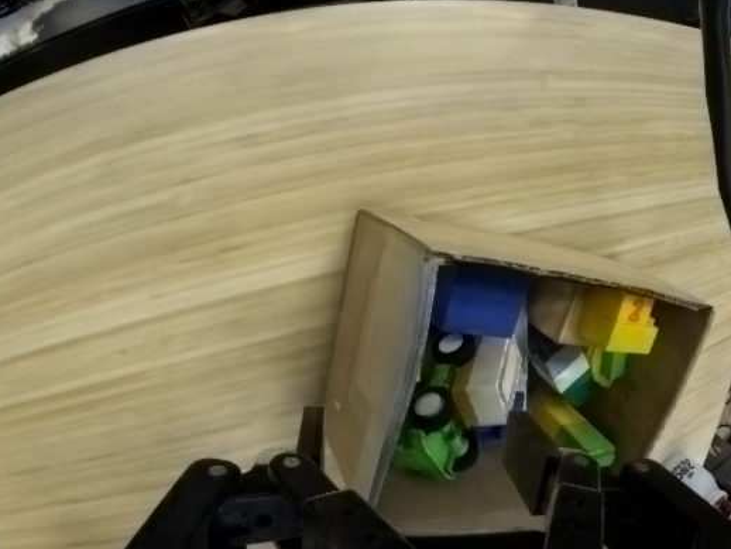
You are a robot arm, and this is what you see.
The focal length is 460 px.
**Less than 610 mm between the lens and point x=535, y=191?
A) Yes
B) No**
A) Yes

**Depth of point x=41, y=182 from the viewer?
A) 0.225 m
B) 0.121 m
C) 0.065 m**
A) 0.225 m

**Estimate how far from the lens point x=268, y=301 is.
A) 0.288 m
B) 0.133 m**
A) 0.288 m

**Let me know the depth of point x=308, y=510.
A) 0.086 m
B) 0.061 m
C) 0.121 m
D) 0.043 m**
A) 0.086 m

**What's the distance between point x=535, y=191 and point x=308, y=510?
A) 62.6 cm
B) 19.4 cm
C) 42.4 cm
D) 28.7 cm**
D) 28.7 cm

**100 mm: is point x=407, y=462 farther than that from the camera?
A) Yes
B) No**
A) Yes

